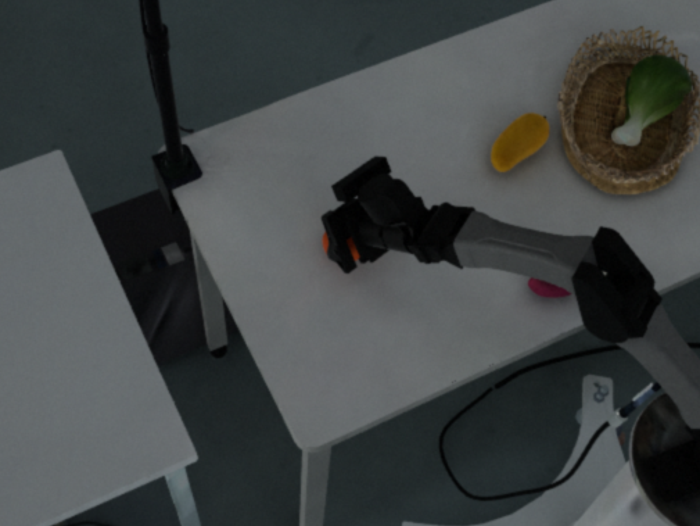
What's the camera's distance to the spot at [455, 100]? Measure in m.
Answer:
Approximately 1.90 metres
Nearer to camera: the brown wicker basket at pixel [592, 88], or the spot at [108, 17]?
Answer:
The brown wicker basket at pixel [592, 88]
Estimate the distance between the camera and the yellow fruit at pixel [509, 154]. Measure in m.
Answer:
Approximately 1.80 metres
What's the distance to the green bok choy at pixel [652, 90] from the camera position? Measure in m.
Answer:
Approximately 1.84 metres
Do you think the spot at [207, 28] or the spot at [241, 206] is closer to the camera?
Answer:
The spot at [241, 206]
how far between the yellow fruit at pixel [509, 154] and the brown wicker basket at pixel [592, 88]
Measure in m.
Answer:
Approximately 0.24 metres
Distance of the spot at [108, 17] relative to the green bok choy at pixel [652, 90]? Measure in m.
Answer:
Approximately 1.65 metres
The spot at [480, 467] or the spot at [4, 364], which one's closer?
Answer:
The spot at [4, 364]
